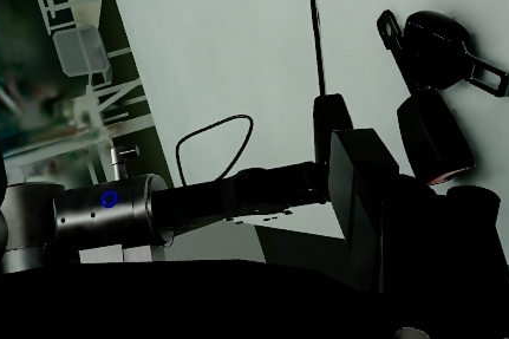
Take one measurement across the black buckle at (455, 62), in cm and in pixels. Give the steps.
True size ≈ 4.7 cm
Edge pixels: (449, 87), (464, 27)
Size in the image = √((464 - 449)² + (87 - 27)²) = 62 px
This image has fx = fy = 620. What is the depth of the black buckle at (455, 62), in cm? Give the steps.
Depth = focal length · true size / size in the image = 620 · 4.7 / 62 = 47.0 cm
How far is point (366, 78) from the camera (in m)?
0.628
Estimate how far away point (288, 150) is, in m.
0.906
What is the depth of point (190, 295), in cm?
7.5
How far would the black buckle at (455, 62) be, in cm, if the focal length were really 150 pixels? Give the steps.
Depth = focal length · true size / size in the image = 150 · 4.7 / 62 = 11.4 cm
